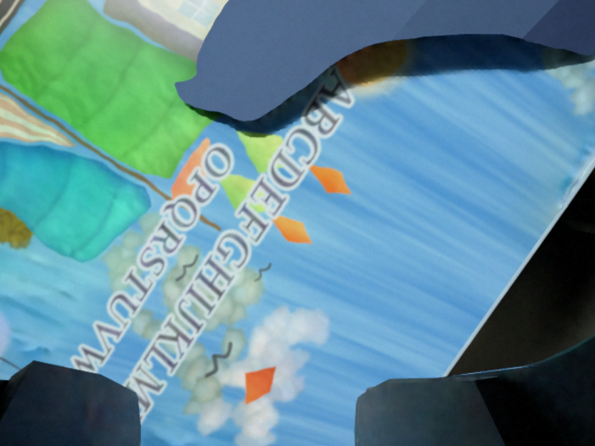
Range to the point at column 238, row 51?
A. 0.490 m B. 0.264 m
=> B
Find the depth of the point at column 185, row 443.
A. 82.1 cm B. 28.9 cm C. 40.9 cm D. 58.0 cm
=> B
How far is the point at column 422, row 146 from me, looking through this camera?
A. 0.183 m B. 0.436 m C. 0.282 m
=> C
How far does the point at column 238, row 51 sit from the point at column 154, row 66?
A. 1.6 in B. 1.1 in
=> A
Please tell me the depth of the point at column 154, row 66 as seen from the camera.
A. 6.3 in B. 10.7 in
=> B
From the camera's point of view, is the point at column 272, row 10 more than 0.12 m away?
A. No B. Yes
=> B
